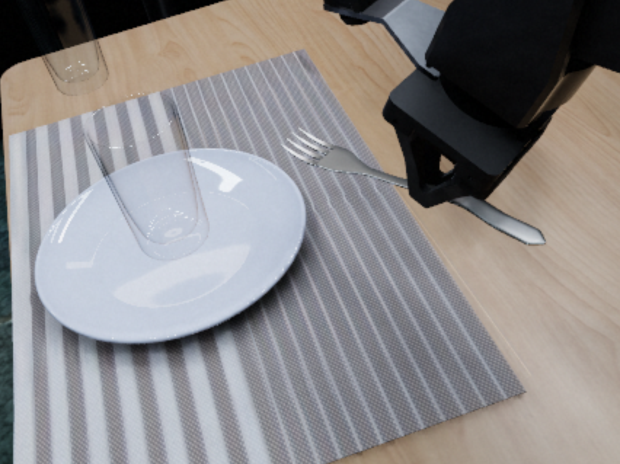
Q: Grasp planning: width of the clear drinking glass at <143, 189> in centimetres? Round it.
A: Approx. 6 cm.
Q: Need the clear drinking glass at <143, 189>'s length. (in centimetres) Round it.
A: Approx. 12 cm.
